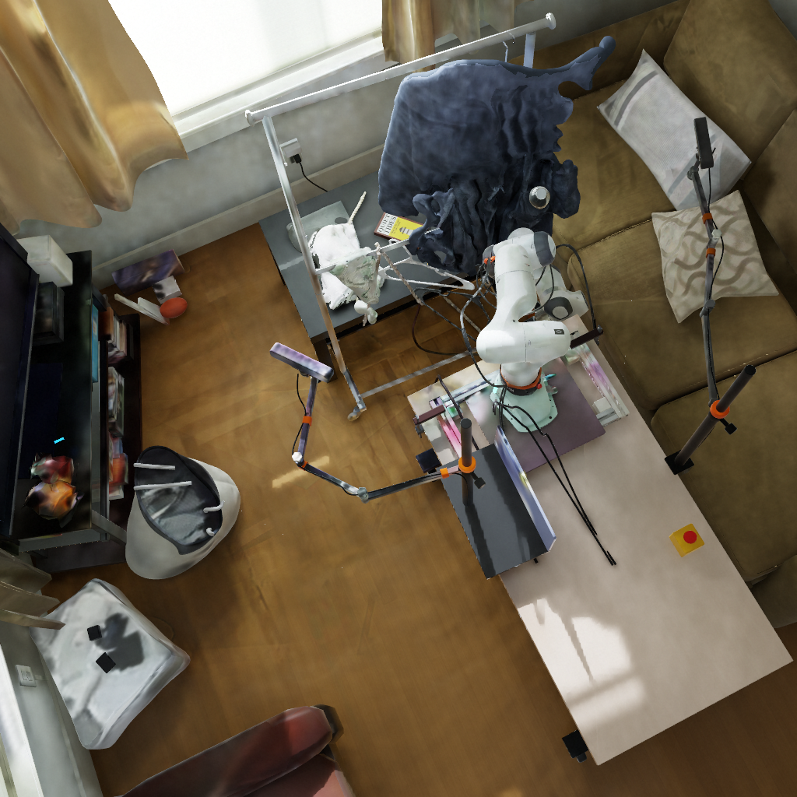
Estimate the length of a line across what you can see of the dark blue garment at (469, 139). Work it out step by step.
Physical size ≈ 54.5 cm
Opposite edges: (390, 122), (573, 163)
Size in pixels = sqrt((573 - 390)^2 + (163 - 122)^2) = 188 px
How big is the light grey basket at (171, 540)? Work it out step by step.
Physical size ≈ 38.3 cm
Opposite edges: (131, 509), (235, 521)
Size in pixels = sqrt((235 - 131)^2 + (521 - 509)^2) = 105 px
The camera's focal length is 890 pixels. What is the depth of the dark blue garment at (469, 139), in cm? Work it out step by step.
Distance from the camera = focal length * physical size / size in pixels = 890 * 54.5 / 188 = 258.0 cm
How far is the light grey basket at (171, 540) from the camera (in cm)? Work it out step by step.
Distance from the camera = focal length * physical size / size in pixels = 890 * 38.3 / 105 = 324.6 cm
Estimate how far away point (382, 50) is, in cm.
325.4
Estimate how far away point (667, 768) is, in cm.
305.3
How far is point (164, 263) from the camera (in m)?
3.776
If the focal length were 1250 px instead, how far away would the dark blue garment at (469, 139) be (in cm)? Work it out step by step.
Distance from the camera = focal length * physical size / size in pixels = 1250 * 54.5 / 188 = 362.4 cm
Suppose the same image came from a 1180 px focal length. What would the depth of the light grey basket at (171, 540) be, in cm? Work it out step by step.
Distance from the camera = focal length * physical size / size in pixels = 1180 * 38.3 / 105 = 430.4 cm
